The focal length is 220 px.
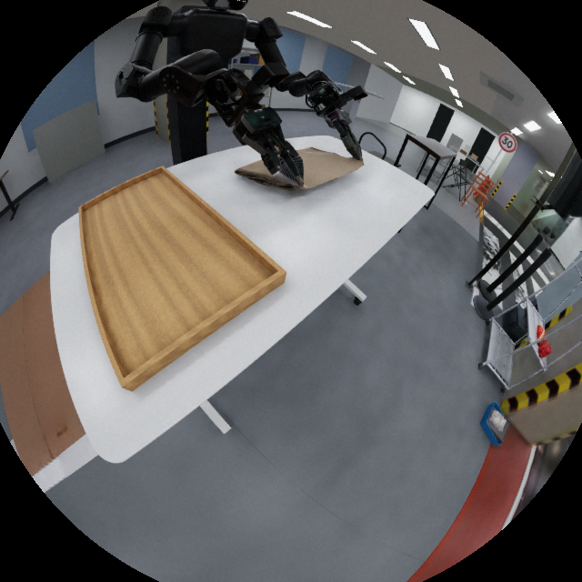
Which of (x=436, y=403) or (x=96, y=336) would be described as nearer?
(x=96, y=336)

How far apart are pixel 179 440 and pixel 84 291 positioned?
0.836m

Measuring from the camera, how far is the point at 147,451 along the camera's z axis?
26.02 inches

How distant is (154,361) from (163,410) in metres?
0.059

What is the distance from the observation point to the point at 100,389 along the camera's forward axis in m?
0.185

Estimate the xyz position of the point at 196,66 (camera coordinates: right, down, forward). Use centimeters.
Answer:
(-17.2, -40.9, 22.3)

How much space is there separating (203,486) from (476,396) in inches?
68.33

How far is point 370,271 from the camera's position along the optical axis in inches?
59.52

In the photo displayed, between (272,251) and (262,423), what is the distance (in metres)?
0.834

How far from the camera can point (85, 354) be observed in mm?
204

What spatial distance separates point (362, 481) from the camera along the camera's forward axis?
2.398 ft

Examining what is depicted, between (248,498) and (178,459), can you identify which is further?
(178,459)

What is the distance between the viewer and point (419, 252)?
178.7 centimetres

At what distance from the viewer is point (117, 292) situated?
0.260m

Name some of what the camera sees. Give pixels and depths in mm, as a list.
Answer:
- blue bin (486, 429): 859 mm
- wooden tray wall (249, 296): 273 mm
- rack (498, 351): 1182 mm

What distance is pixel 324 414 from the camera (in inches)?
36.32

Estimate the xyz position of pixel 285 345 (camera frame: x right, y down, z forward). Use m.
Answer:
(-0.030, 0.277, 1.101)

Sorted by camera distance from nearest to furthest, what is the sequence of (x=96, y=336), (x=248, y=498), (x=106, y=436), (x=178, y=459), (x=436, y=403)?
1. (x=106, y=436)
2. (x=96, y=336)
3. (x=248, y=498)
4. (x=178, y=459)
5. (x=436, y=403)
